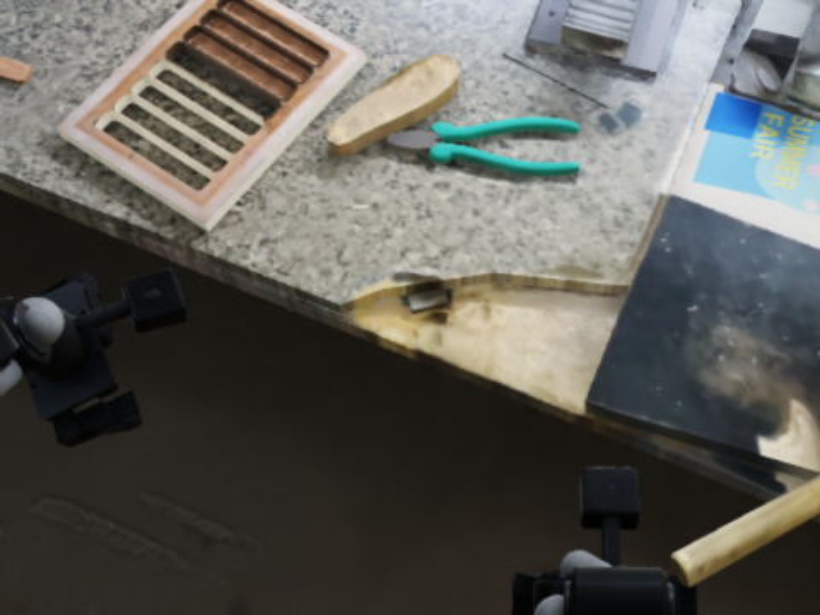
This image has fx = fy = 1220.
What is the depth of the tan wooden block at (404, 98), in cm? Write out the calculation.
Physical size ~ 14.5 cm
Edge pixels: (326, 141), (459, 68)
Size in the image = sqrt((459 - 326)**2 + (141 - 68)**2) = 152 px
Distance = focal length * physical size / size in the image = 1220 * 14.5 / 152 = 116.4 cm
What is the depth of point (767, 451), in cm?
101.5
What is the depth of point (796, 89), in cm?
113.9
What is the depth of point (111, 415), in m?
0.995
